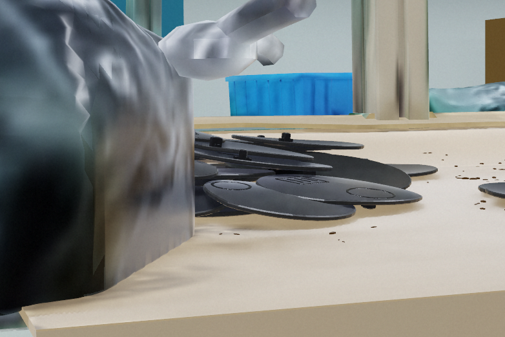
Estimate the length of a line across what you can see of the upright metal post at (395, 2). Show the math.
Actual size ~ 5.4 cm
Opposite edges: (351, 3), (428, 2)
Size in the image = sqrt((428 - 351)**2 + (3 - 2)**2) = 77 px
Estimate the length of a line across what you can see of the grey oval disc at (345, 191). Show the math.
Actual size ~ 6.1 cm
Opposite edges: (256, 180), (417, 201)
Size in the image = sqrt((417 - 256)**2 + (201 - 180)**2) = 162 px
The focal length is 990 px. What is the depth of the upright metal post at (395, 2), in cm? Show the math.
Distance = focal length * actual size / size in the image = 990 * 5.4 / 77 = 69.4 cm
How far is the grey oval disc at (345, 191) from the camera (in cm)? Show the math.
Distance = focal length * actual size / size in the image = 990 * 6.1 / 162 = 37.3 cm
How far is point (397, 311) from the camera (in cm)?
21.5
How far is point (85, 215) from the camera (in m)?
0.218
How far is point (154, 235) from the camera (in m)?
0.266
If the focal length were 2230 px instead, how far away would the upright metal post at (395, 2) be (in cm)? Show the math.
Distance = focal length * actual size / size in the image = 2230 * 5.4 / 77 = 156.4 cm
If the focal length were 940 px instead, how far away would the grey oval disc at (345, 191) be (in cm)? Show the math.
Distance = focal length * actual size / size in the image = 940 * 6.1 / 162 = 35.4 cm
